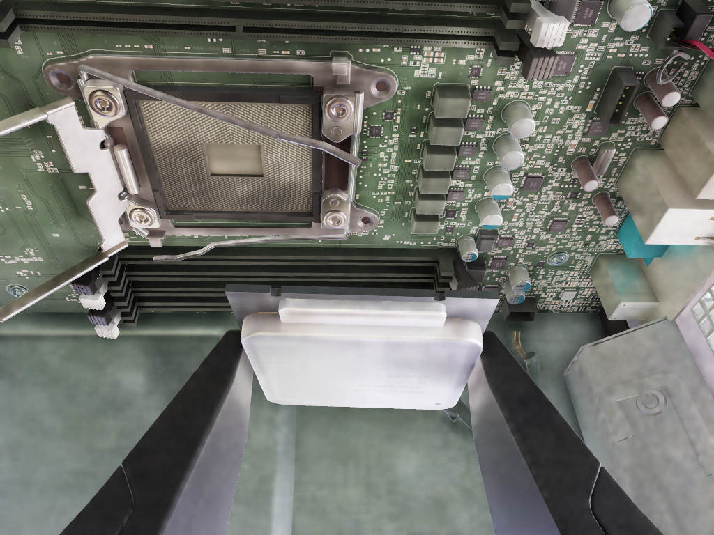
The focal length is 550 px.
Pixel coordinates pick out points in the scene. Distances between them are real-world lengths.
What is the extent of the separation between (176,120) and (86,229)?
0.068 meters

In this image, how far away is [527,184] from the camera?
7.80 inches

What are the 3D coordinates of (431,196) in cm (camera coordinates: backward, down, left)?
(-19.6, -2.5, -2.6)

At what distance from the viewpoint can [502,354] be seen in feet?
0.331

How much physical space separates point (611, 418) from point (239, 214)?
156mm

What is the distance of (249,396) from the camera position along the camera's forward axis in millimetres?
109

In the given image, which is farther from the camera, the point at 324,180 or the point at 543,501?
the point at 324,180

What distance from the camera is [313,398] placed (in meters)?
0.120

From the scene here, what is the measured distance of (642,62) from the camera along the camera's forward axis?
16.4cm

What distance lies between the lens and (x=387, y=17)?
0.493 feet

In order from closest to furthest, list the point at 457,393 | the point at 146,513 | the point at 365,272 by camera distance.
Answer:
the point at 146,513, the point at 457,393, the point at 365,272

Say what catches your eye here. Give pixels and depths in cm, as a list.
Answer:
- silver cpu chip (287, 327): 9.2 cm

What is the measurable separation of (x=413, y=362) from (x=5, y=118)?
0.153m

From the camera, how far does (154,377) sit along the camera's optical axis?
0.759 ft

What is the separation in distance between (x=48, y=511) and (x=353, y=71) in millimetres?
184

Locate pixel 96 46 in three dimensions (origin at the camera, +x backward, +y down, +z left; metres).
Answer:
(-0.155, -0.062, 0.073)

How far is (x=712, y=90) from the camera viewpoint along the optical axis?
0.163 meters

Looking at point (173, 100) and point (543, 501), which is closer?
point (543, 501)
